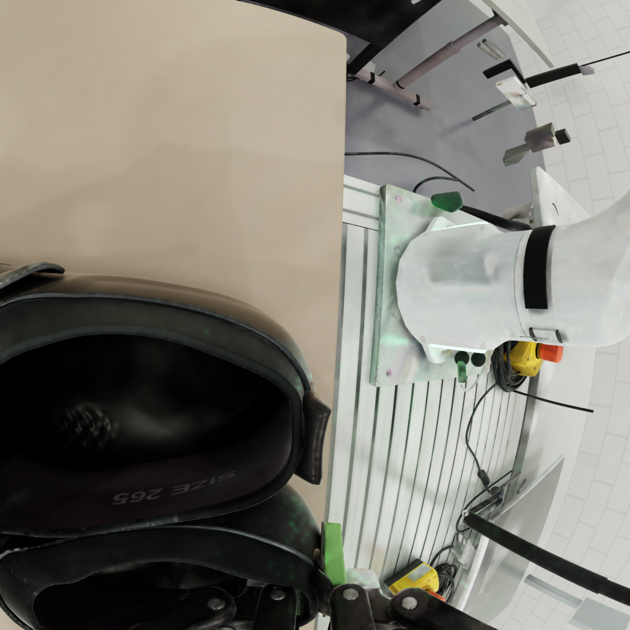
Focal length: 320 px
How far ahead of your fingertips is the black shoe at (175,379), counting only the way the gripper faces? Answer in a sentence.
The forward distance from the fingertips along the tool axis to the black shoe at (175,379) is 0.7 cm.
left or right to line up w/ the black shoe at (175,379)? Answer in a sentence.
Relative to the gripper, the black shoe at (175,379) is on the left.
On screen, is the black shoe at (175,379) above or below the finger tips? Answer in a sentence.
In the image, the black shoe at (175,379) is above the finger tips.
